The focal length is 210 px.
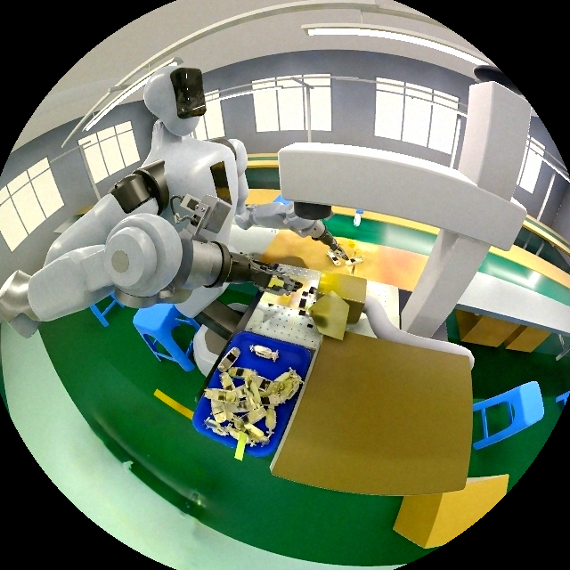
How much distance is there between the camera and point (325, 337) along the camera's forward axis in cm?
44.8

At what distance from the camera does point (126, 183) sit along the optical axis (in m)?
0.31

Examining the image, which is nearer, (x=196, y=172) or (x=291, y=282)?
(x=291, y=282)

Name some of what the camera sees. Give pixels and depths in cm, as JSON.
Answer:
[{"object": "blue stool", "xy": [161, 318], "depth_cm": 104.6}, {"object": "brown rectangular slab", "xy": [423, 415], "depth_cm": 29.4}]

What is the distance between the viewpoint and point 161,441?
2.957ft

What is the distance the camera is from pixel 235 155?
589 mm

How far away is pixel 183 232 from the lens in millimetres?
243

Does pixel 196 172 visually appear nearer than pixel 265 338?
Yes

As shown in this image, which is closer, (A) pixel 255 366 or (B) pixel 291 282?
(B) pixel 291 282

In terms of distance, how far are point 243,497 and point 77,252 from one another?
1.30m

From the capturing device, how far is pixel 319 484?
0.24 meters

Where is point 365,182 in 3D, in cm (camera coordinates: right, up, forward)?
(14.7, 18.8, 33.3)

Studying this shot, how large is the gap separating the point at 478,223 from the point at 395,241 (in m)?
0.81

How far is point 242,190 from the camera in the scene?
76.2 cm

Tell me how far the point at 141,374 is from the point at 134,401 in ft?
0.73

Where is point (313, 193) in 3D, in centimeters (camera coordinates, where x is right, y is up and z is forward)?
(5.6, 18.1, 38.7)

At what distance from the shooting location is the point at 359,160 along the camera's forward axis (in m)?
0.31

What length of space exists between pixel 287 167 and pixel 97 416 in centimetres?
199.4
